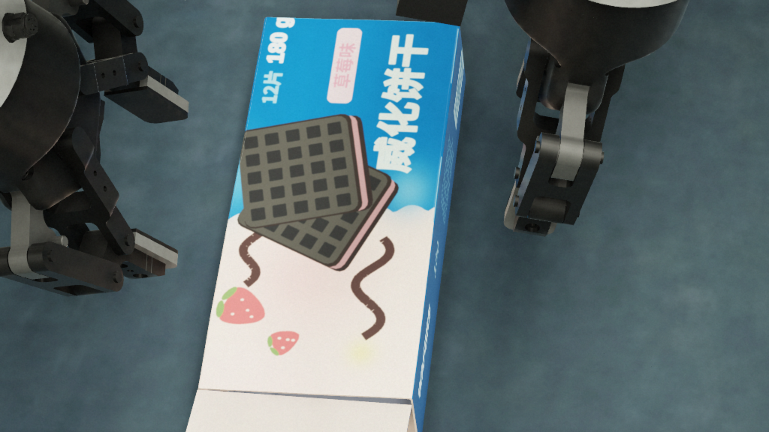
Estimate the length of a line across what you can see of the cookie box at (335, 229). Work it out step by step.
Physical size ≈ 10.0 cm
Edges: (228, 216), (445, 243)
Apparent size = √((445 - 228)² + (243 - 216)²) = 219 px
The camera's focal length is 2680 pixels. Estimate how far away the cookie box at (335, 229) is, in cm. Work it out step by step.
Depth = focal length · physical size / apparent size = 2680 · 10.0 / 219 = 122.4 cm
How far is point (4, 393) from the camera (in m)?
1.233
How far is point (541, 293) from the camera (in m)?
1.239
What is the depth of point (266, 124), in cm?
125.3
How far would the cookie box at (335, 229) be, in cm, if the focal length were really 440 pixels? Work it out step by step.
Depth = focal length · physical size / apparent size = 440 · 10.0 / 219 = 20.1 cm
